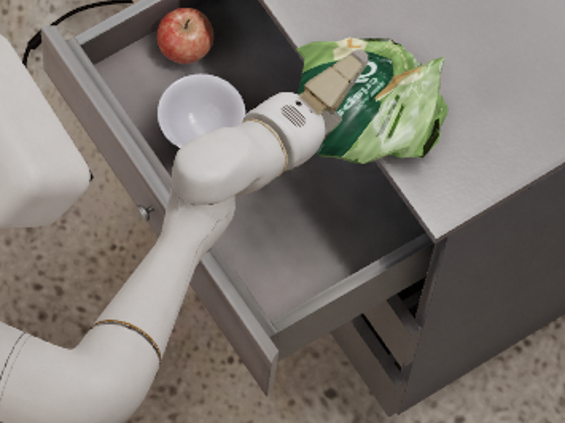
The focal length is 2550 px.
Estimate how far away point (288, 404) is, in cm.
402.1
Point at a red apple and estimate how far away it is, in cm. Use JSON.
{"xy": [185, 31], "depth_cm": 362.3}
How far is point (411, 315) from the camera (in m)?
3.63
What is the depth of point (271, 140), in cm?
311.0
